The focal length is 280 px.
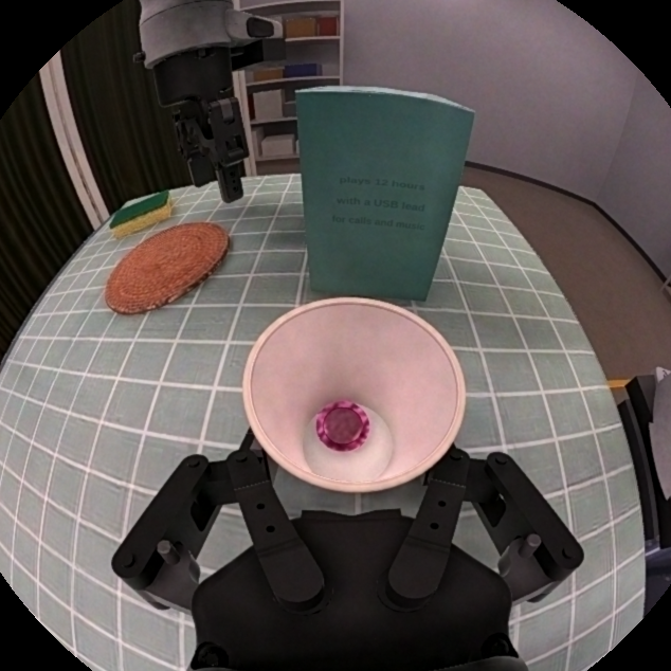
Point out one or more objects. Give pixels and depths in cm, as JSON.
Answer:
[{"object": "teal cardboard box", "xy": [379, 211], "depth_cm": 16.8}, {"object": "reddish-brown disc", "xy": [153, 274], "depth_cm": 24.6}]

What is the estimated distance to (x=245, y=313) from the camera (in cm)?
21.8

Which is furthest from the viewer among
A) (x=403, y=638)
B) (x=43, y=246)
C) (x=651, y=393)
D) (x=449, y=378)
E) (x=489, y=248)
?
(x=43, y=246)

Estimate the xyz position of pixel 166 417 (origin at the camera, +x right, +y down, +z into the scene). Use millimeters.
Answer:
(-115, 54, 161)

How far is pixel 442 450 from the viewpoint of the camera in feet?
0.236

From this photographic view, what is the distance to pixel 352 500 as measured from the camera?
0.134 meters

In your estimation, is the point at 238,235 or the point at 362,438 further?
the point at 238,235

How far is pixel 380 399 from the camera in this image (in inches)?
5.85

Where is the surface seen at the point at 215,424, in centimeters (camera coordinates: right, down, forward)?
(-7.6, 5.6, 16.0)

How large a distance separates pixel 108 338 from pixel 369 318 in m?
0.245

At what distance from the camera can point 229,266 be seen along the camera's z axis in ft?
0.848

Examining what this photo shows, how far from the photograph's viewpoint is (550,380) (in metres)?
0.176

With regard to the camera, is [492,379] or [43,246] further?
[43,246]

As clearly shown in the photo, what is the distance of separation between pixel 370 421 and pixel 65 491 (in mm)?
236

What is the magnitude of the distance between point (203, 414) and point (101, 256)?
1.096 feet

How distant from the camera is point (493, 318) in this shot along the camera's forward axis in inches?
8.49

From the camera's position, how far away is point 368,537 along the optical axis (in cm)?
6.4

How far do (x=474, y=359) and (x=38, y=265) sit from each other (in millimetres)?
949
